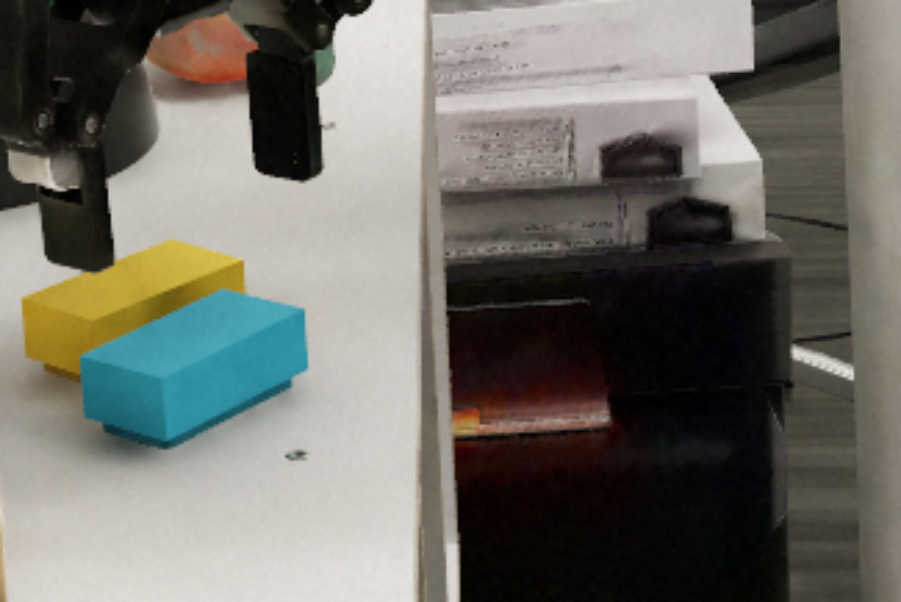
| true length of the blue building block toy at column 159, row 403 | 7.2 centimeters |
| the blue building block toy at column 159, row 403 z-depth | 99.2 centimeters |
